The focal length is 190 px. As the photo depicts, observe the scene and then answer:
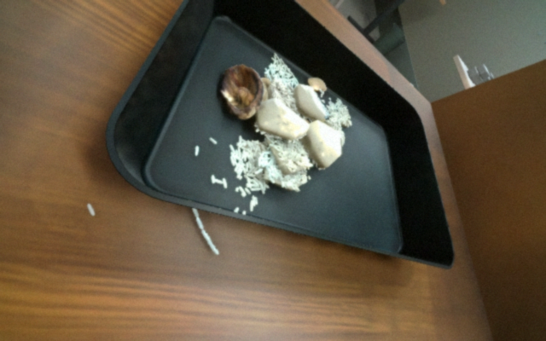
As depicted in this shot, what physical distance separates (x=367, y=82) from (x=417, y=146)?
101 millimetres

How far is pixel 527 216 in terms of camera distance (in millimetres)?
277

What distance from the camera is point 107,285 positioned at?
0.09 metres

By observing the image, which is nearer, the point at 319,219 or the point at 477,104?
the point at 319,219

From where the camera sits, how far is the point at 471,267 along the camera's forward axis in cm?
29.9

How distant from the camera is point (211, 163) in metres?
0.12

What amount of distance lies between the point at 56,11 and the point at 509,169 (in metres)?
0.54

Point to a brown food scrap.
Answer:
(241,80)

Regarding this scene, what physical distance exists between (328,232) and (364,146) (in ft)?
0.42

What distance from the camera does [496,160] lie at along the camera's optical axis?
32.5 centimetres

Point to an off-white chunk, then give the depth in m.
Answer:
[304,103], 0.164 m

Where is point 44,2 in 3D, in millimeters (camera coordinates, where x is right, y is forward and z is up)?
(-125, 106, 92)

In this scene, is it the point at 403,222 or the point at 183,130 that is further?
the point at 403,222

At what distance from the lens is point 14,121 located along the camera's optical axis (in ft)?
0.28

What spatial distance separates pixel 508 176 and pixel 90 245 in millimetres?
506

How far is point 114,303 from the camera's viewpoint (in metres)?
0.09

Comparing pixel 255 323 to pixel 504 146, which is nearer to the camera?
pixel 255 323

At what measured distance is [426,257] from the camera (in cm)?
18.6

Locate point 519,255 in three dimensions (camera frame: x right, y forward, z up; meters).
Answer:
(0.345, 0.271, -0.119)
